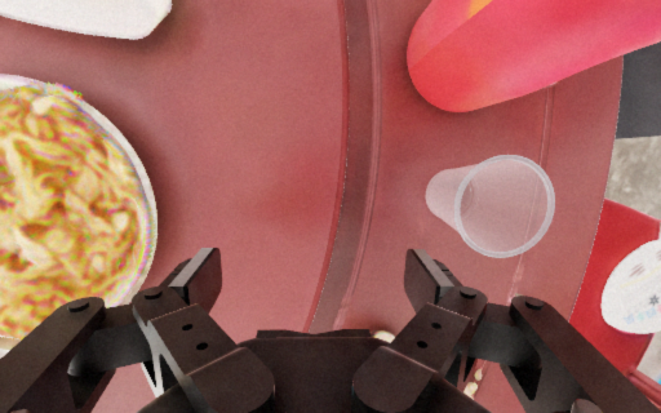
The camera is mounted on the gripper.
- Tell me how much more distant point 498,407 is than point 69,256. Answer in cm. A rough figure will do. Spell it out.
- eleven centimetres
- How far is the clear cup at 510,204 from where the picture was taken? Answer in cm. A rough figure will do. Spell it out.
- twenty-five centimetres
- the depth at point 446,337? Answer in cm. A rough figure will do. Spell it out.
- eight centimetres
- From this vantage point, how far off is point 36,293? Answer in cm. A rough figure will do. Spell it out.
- twenty-one centimetres
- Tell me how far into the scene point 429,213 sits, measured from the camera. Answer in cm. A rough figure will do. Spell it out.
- twenty-nine centimetres
